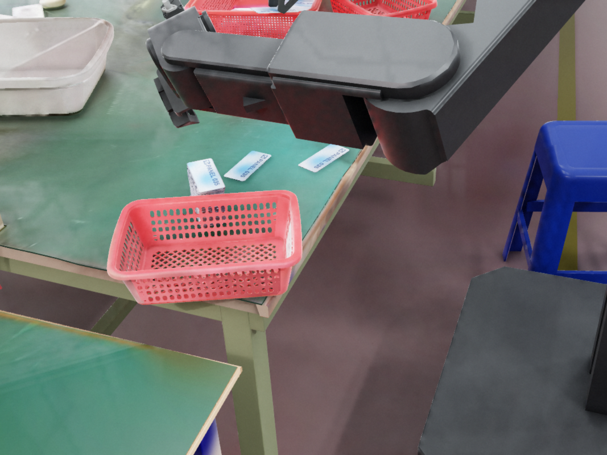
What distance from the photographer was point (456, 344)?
157.9cm

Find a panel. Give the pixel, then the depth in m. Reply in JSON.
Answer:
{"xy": [243, 169], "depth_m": 1.198}

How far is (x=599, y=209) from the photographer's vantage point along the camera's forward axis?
6.803 ft

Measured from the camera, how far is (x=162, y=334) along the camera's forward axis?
1997mm

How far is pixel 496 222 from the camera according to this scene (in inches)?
91.20

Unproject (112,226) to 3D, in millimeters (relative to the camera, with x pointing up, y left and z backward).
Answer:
(1, 261, -1096)

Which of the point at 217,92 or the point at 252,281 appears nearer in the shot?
the point at 217,92

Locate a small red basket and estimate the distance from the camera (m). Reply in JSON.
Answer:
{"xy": [289, 228], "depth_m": 0.994}

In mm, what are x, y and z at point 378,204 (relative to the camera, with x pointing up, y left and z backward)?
(70, -228, -2423)

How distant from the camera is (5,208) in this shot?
1.146 meters

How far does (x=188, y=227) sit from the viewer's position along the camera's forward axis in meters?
1.085

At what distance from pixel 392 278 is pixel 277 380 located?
0.463 metres

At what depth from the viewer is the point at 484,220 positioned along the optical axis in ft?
7.640

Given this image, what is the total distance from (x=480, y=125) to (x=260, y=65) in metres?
2.156

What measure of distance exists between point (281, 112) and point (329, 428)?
1094mm

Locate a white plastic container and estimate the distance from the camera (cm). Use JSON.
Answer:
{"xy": [45, 82], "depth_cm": 130.4}

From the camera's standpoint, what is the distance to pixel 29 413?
831 millimetres

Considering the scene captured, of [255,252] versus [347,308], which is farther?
[347,308]

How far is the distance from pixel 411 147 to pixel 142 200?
44.6 centimetres

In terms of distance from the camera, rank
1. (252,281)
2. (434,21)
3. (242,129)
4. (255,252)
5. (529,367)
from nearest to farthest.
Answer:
(434,21)
(252,281)
(255,252)
(242,129)
(529,367)
